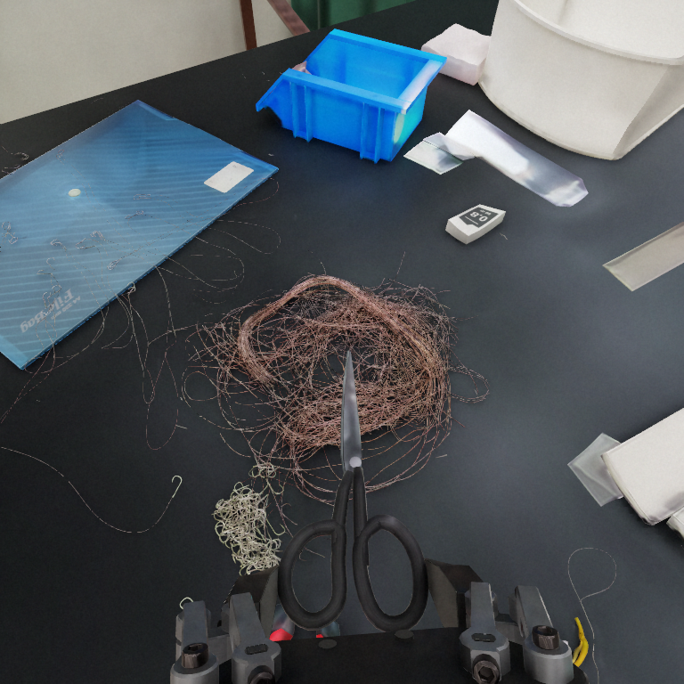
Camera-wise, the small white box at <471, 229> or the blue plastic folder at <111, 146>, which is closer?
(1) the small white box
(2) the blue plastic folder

(1)

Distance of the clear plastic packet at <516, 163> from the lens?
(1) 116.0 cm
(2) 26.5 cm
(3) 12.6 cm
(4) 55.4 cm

(4)

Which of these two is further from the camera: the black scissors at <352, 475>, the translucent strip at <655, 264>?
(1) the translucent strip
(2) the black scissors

(1)

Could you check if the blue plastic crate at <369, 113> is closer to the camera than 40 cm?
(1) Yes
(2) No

(2)

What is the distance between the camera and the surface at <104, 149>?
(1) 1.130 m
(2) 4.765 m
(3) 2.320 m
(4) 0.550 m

(4)

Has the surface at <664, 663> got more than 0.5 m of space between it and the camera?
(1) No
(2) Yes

(1)

